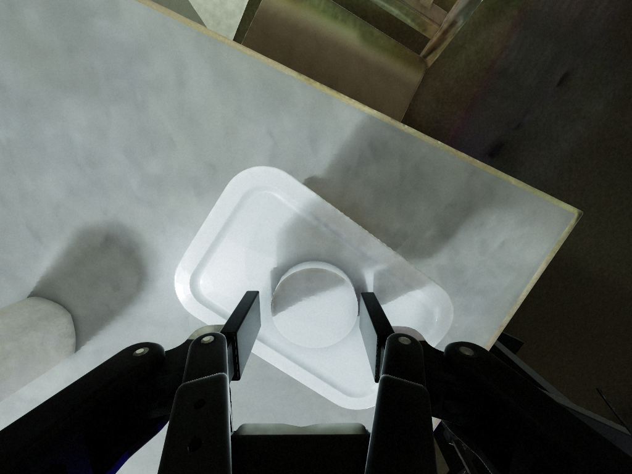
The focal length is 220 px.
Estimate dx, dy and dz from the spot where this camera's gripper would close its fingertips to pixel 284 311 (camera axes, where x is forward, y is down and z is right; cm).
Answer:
(0.0, 0.2, -1.4)

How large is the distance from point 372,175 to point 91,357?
1.579ft

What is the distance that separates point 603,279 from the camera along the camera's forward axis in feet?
3.573

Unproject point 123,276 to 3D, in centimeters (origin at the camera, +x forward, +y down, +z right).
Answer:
(30.8, 5.4, -26.4)

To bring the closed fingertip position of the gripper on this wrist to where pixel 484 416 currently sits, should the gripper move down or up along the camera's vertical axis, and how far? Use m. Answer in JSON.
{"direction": "down", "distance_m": 0.020}

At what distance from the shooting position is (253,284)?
0.137 m

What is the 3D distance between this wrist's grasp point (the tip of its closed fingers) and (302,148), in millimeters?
207

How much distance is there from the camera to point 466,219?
288 millimetres

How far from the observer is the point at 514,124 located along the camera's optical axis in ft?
3.143

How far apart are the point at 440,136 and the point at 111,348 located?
121.2 centimetres

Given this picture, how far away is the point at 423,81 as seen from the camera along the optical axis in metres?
0.930

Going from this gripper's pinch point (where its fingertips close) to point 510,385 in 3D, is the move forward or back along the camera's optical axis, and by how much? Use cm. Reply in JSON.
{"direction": "back", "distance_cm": 6.8}

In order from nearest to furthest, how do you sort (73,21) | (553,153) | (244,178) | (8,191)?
1. (244,178)
2. (73,21)
3. (8,191)
4. (553,153)

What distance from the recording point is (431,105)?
0.947 meters

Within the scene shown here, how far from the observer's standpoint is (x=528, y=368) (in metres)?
0.726

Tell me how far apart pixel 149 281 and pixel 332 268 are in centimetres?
30.3

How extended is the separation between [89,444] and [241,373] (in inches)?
1.72

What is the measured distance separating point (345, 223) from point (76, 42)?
378mm

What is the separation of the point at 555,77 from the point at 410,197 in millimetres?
1232

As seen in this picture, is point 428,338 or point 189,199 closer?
point 428,338

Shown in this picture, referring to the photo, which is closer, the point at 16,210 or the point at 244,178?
the point at 244,178

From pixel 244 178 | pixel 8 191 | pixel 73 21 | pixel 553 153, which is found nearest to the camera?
pixel 244 178

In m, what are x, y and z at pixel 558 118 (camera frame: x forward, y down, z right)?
(0.951, -0.503, 1.025)

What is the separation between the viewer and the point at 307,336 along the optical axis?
131 millimetres

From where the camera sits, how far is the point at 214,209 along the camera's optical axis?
4.99 inches

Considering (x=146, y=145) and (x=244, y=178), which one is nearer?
(x=244, y=178)

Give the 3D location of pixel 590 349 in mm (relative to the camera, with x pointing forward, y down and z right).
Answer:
(1163, 579, 1422)
